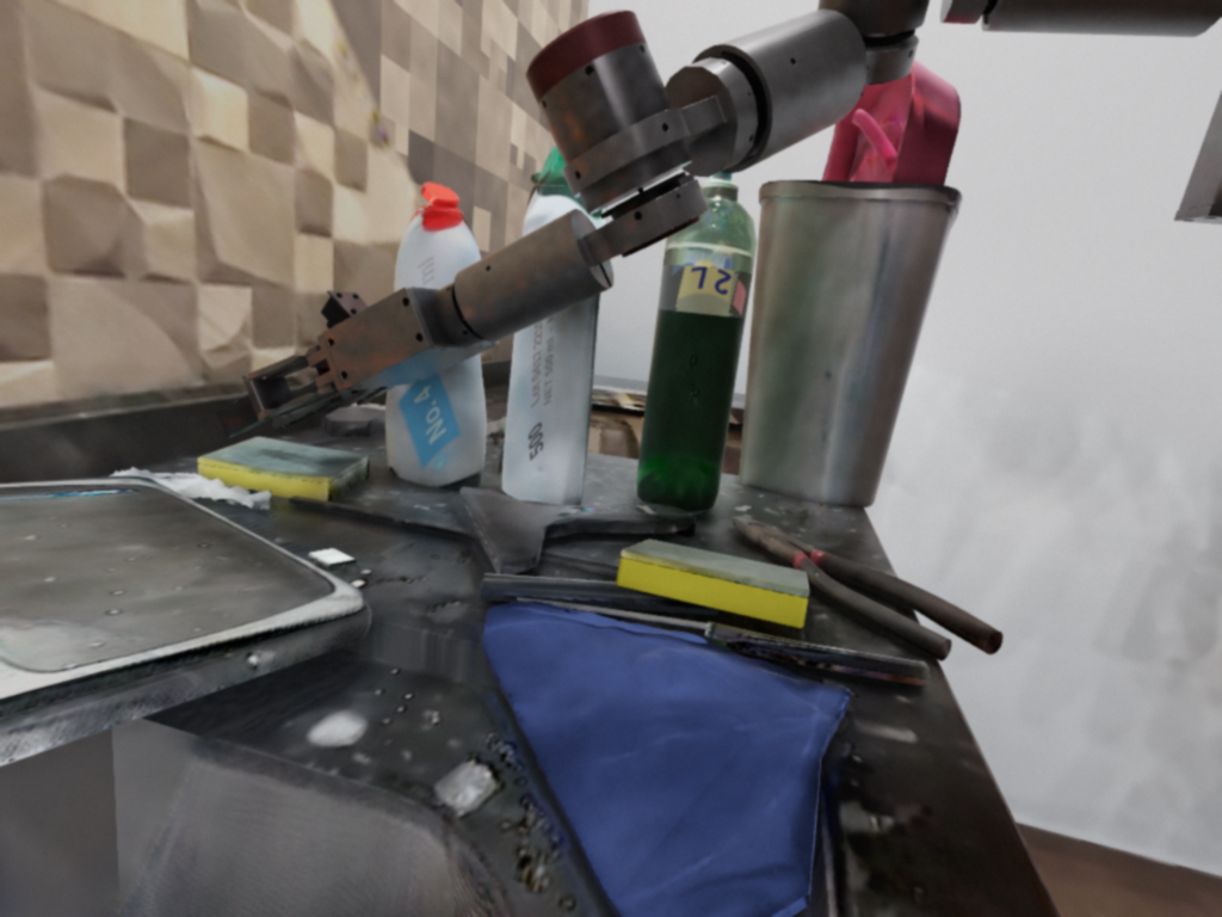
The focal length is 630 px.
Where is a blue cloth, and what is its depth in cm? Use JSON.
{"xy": [672, 786], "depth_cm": 23.0}
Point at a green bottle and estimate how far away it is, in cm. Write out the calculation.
Pixel: (683, 379)
Opposite edges: (652, 348), (738, 361)
Size in pixels = √((738 - 652)² + (361 - 348)²) = 87 px
True size ≈ 7.2 cm
Depth = focal length × true size / size in pixels = 630 × 7.2 / 87 = 52.1 cm
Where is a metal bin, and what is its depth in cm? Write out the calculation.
Pixel: (857, 277)
Opposite edges: (838, 505), (861, 181)
Size in pixels = √((861 - 838)² + (505 - 181)²) = 325 px
True size ≈ 29.3 cm
Depth = focal length × true size / size in pixels = 630 × 29.3 / 325 = 56.8 cm
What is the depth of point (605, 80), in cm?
31.2
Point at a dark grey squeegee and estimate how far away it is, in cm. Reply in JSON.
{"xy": [510, 518], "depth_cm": 44.3}
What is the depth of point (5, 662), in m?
0.22
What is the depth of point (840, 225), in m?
0.56
